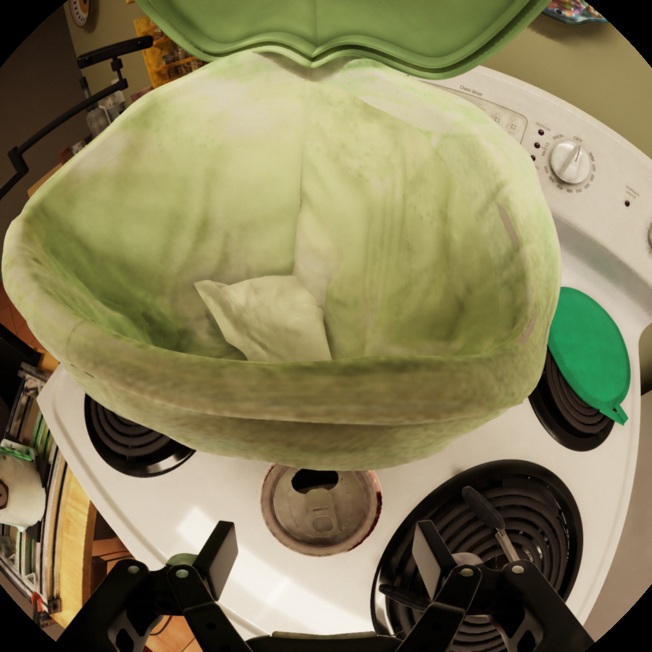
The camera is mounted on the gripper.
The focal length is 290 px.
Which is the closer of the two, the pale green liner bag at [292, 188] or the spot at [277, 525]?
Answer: The spot at [277, 525].
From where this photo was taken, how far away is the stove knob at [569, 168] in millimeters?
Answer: 192 mm.
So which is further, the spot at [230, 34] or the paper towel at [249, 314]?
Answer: The paper towel at [249, 314].
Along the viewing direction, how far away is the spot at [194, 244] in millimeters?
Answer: 224 mm.
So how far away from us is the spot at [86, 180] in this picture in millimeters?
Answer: 130 mm.
